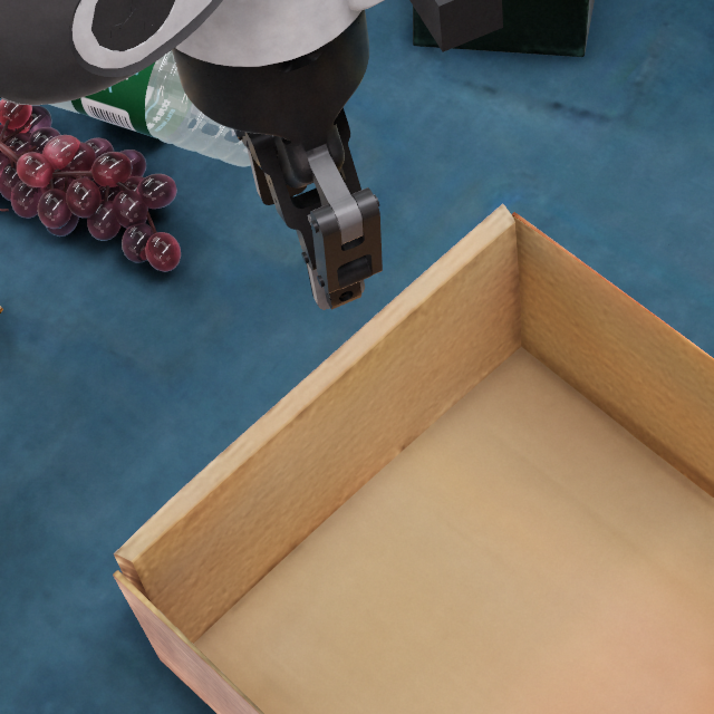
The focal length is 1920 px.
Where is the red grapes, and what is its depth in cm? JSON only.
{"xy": [84, 180], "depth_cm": 105.0}
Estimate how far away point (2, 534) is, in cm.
97.8
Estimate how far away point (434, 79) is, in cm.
110.9
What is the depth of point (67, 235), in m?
1.075
